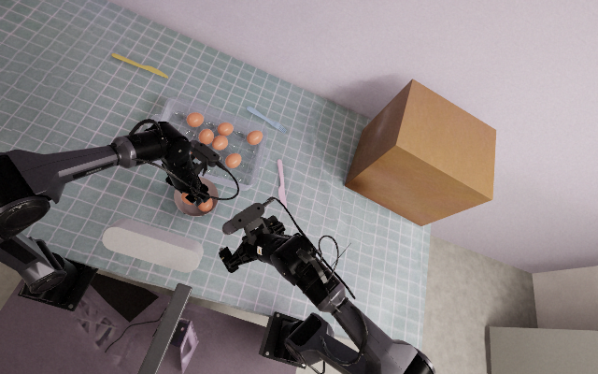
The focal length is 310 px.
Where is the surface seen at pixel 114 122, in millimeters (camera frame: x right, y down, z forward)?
(-535, -188, 893)

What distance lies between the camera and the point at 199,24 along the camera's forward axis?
1.03 m

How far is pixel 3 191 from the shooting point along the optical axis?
40.0 centimetres

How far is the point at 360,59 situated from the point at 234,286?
802 millimetres

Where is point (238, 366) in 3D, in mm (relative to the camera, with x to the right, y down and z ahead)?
(-176, 525, 899)

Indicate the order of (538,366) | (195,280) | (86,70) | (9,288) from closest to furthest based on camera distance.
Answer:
(195,280)
(86,70)
(9,288)
(538,366)

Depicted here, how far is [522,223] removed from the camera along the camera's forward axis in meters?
1.68

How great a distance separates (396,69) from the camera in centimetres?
100.8

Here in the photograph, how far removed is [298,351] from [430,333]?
1.48 meters

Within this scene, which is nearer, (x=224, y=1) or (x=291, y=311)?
(x=291, y=311)

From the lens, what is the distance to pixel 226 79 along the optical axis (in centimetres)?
107.9

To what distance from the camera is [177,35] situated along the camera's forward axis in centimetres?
107.6

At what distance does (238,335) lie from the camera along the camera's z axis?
3.050 feet

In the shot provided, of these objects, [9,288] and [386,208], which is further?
[9,288]

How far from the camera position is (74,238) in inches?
29.76

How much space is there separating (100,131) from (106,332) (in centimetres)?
55.0

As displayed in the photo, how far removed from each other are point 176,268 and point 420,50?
3.075ft
